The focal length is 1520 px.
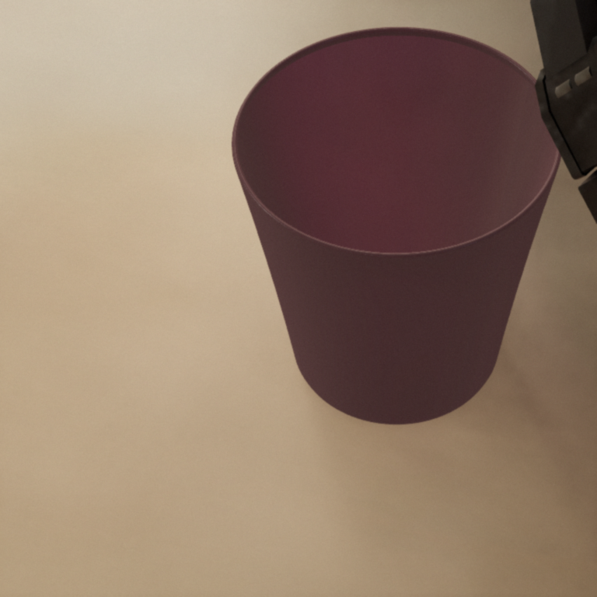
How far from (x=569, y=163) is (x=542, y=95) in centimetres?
1.5

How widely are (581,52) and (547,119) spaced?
0.056 ft

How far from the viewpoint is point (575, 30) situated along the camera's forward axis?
29.5cm

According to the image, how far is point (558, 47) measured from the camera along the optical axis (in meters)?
0.300

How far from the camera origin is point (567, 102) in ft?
0.983

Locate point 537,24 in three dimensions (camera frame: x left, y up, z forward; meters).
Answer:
(-0.048, 0.055, 0.306)

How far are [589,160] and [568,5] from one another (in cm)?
3.1

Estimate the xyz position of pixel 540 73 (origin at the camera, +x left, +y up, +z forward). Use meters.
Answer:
(-0.049, 0.046, 0.308)

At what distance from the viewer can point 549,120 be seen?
1.001ft

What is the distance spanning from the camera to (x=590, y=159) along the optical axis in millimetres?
301

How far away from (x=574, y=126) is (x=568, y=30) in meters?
0.019

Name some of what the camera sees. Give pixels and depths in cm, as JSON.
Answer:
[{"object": "purple plastic cup", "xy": [416, 200], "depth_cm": 43.1}]

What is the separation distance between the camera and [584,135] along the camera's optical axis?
0.982 feet

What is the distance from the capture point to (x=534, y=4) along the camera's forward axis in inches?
12.07

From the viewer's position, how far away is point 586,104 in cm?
29.5
